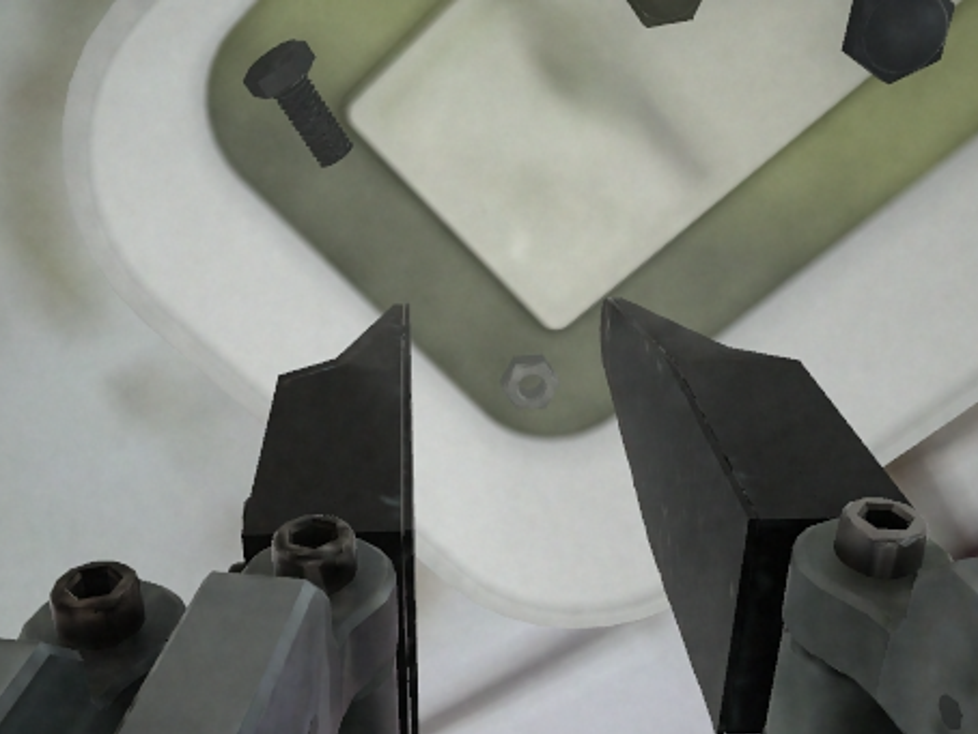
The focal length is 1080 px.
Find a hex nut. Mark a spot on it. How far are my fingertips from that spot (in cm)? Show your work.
Where the fingertips would meet: at (505, 322), depth ≈ 13.2 cm
Hex nut: at (543, 397), depth ≈ 21.2 cm
Forward = object depth - fingertip depth = 21.2 - 13.2 = 8.0 cm
Right of the fingertips ≈ 1.4 cm
Down from the fingertips ≈ 0.7 cm
Total distance = √(forward² + right² + down²) = √(8.0² + 1.4² + 0.7²) = 8.2 cm
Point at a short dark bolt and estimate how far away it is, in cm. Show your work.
Location: (311, 113)
Opposite edges: (264, 54), (353, 145)
Apparent span = √((353 - 264)² + (145 - 54)²) = 127 px
Physical span ≈ 2.1 cm
Distance from the camera = focal length × physical span / apparent span = 1080 × 2.1 / 127 = 17.9 cm
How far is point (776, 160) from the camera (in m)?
0.195
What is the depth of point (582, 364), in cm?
21.4
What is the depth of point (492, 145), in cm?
19.0
